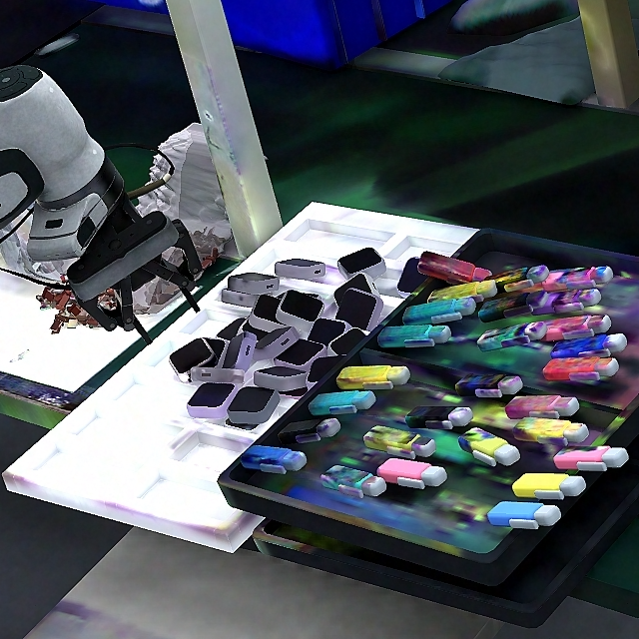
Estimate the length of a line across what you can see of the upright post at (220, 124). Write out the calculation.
Physical size ≈ 5.9 cm
Edge pixels: (203, 130), (252, 116)
Apparent size = √((252 - 203)² + (130 - 116)²) = 51 px
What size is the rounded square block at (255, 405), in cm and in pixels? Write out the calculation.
Physical size ≈ 5.0 cm
Edge pixels: (230, 404), (276, 406)
Apparent size = √((276 - 230)² + (406 - 404)²) = 46 px
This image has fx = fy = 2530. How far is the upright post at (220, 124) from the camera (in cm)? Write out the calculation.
Depth = focal length · physical size / apparent size = 2530 · 5.9 / 51 = 292.7 cm
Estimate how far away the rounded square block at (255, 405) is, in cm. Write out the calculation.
Depth = focal length · physical size / apparent size = 2530 · 5.0 / 46 = 275.0 cm
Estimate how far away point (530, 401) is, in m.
2.421
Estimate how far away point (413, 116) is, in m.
3.260
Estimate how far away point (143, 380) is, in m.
2.822
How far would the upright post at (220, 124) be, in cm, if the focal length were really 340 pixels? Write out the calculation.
Depth = focal length · physical size / apparent size = 340 · 5.9 / 51 = 39.3 cm
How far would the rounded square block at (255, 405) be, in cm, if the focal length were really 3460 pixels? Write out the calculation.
Depth = focal length · physical size / apparent size = 3460 · 5.0 / 46 = 376.1 cm
